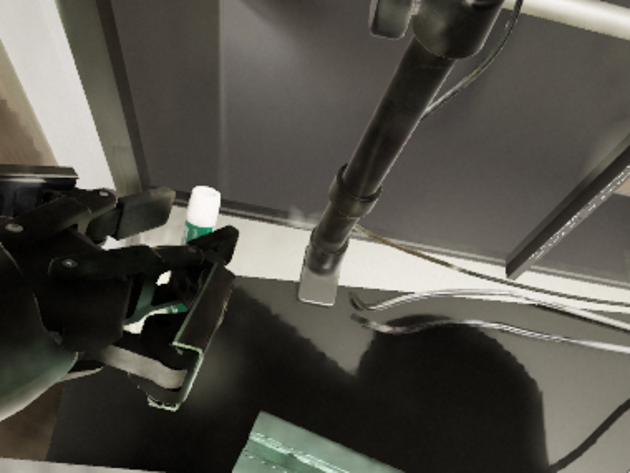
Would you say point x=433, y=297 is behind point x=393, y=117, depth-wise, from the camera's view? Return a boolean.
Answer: true
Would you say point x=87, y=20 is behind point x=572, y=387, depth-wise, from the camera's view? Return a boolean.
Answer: true
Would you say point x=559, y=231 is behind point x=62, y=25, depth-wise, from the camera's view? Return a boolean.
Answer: true
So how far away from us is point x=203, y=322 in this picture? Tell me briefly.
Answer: 19.9 centimetres or so.
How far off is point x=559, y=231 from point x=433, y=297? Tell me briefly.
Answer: Looks like 104.9 centimetres.
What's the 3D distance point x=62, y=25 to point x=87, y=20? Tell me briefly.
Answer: ~9.9 centimetres
